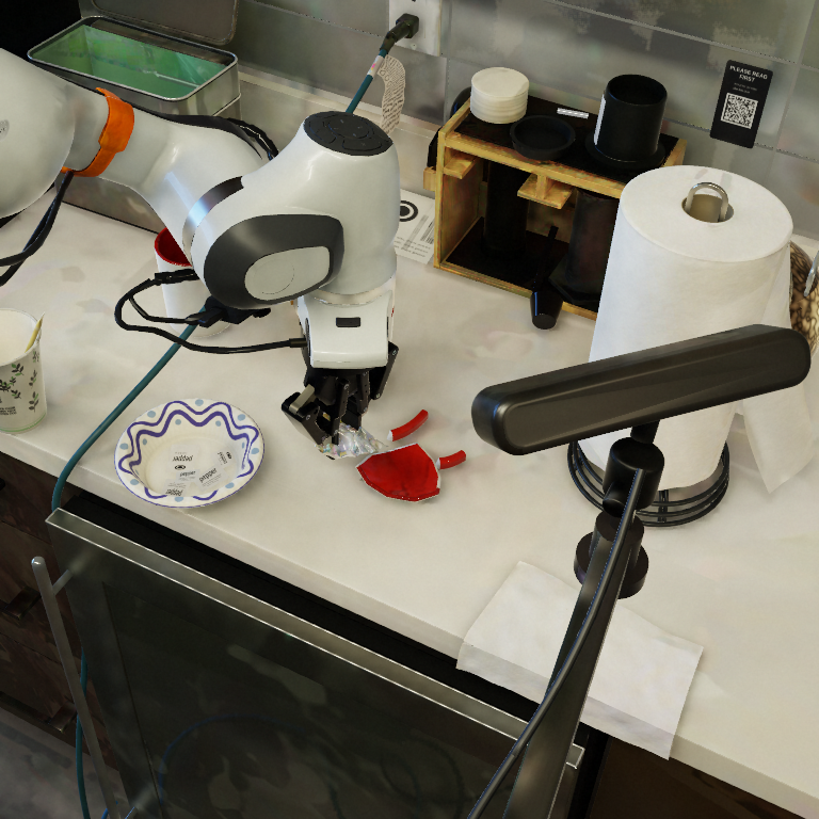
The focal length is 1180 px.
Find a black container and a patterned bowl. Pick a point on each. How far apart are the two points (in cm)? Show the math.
Black container: at (640, 116), depth ≈ 124.6 cm
Patterned bowl: at (211, 417), depth ≈ 124.6 cm
Offset across the image ≈ 55.3 cm
Depth offset = 124.6 - 124.6 = 0.0 cm
Distance = sqrt(offset across the image^2 + depth offset^2) = sqrt(55.3^2 + 0.0^2) = 55.3 cm
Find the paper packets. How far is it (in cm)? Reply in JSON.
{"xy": [185, 461], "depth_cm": 122.7}
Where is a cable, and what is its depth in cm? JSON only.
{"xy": [95, 433], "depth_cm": 121.6}
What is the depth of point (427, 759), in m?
1.188
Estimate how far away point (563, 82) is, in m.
1.392
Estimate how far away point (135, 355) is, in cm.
134.5
